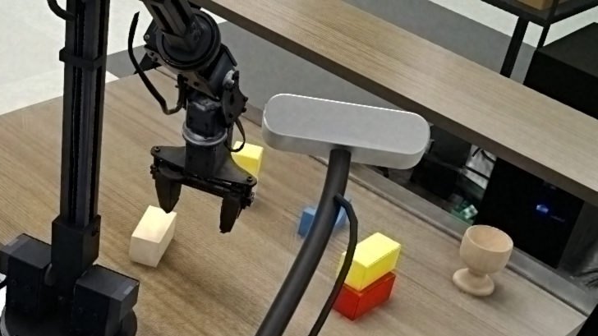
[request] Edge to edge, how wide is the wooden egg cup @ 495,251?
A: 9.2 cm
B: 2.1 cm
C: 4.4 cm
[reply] C
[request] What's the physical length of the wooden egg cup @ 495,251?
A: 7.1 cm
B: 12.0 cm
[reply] A
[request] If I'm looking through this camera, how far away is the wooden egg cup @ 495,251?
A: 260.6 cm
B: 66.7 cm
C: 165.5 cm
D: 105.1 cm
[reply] D
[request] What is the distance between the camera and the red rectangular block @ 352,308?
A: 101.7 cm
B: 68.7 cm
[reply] A
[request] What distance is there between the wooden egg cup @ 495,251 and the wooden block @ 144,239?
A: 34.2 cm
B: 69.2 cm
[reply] A
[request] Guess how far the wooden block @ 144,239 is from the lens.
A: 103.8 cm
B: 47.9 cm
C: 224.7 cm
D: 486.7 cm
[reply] A
